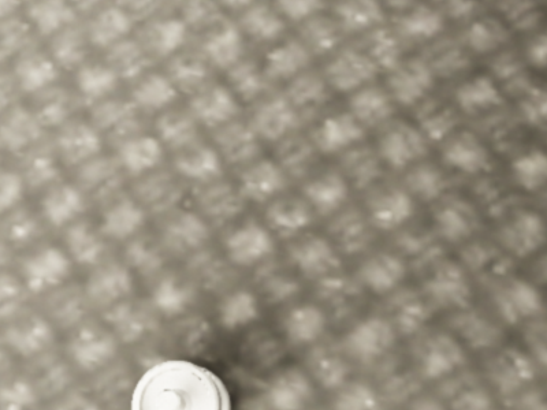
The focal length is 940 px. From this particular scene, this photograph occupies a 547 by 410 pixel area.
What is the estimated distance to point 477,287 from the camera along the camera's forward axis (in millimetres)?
162

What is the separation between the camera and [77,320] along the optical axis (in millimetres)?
164

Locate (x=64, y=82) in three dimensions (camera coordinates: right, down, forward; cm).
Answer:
(-3.9, -2.3, 17.6)

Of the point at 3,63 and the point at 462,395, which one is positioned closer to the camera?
the point at 462,395

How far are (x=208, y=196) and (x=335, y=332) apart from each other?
0.033m

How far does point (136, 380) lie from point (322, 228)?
4.2 centimetres

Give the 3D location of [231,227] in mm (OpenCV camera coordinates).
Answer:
(-7, 4, 167)

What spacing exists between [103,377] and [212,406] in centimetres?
2.7

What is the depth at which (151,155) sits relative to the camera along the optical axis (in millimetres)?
172

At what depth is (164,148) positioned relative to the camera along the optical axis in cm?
17.2

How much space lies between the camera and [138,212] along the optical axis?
0.554ft

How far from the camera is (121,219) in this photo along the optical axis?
16.9 cm

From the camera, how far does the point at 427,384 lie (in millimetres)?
159

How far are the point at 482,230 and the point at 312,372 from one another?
0.039m

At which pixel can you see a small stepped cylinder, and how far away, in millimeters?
(168, 391), 138 millimeters

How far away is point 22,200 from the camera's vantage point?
0.171 m

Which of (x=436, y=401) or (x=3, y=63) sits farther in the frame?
(x=3, y=63)
